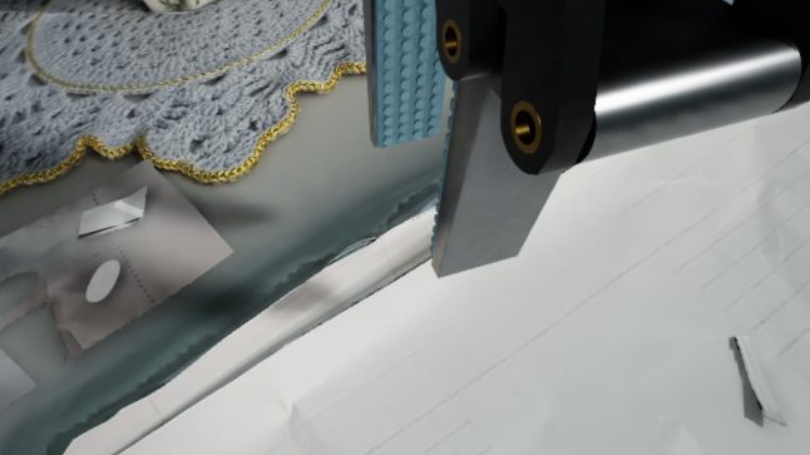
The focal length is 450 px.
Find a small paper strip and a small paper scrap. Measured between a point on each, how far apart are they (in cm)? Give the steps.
Small paper strip: pixel (756, 380), depth: about 14.7 cm
Small paper scrap: pixel (126, 207), depth: about 23.6 cm
Difference across the image: about 26.0 cm
Depth difference = 23.6 - 14.7 = 8.9 cm
Straight-line distance = sqrt(difference across the image^2 + depth difference^2) = sqrt(26.0^2 + 8.9^2) = 27.5 cm
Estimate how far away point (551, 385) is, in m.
0.152
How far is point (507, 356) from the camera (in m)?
0.157
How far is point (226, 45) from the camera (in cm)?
33.3
